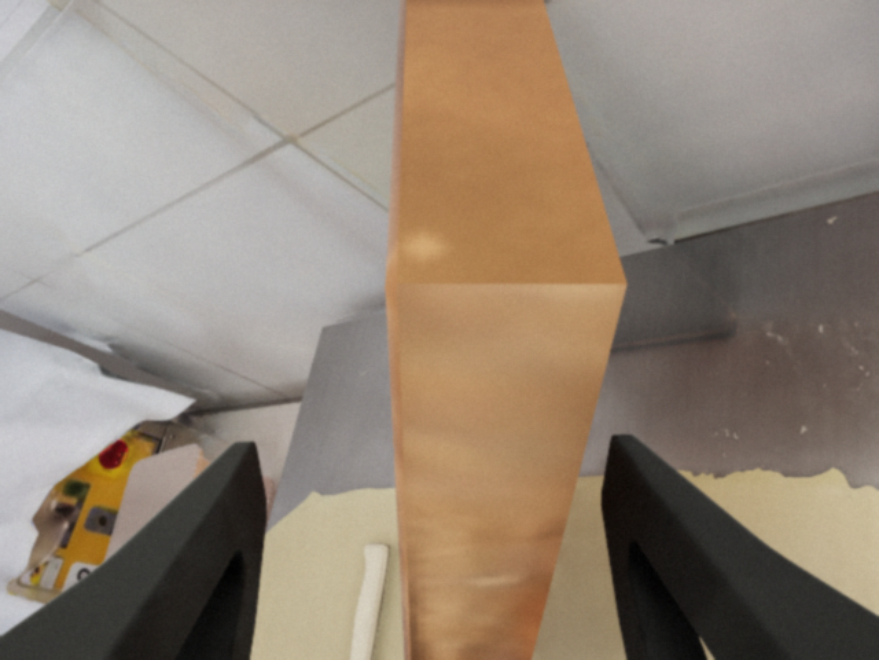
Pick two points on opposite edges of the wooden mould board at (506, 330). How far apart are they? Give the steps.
Actual span ≈ 2.0 cm
Endpoints: (387, 330), (614, 330)
Span in the image = 614 - 387 = 227 px
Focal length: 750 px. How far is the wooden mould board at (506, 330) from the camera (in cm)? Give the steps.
Depth = focal length × actual span / span in the image = 750 × 2.0 / 227 = 6.6 cm
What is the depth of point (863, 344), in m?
0.374
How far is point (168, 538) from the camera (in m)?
0.078
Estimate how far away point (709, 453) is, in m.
0.406
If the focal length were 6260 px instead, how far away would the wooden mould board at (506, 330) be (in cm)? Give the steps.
Depth = focal length × actual span / span in the image = 6260 × 2.0 / 227 = 55.2 cm
